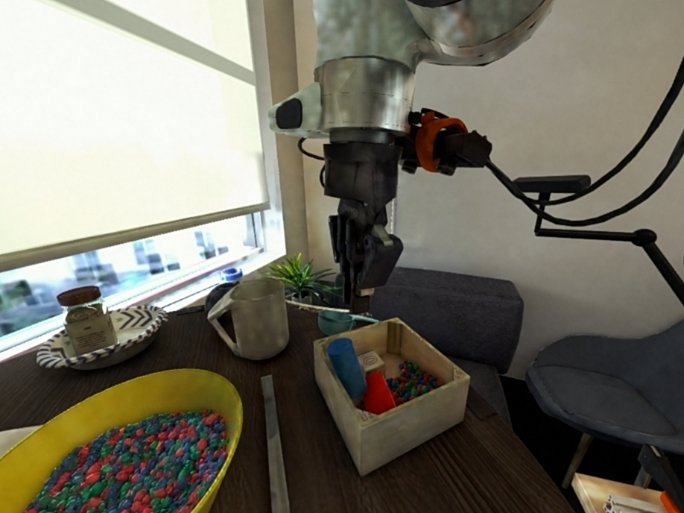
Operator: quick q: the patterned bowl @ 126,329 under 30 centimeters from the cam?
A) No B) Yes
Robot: A)
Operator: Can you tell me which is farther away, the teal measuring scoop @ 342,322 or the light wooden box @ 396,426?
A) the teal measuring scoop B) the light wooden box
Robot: A)
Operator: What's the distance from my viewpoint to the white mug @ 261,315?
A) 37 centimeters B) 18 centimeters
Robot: A)
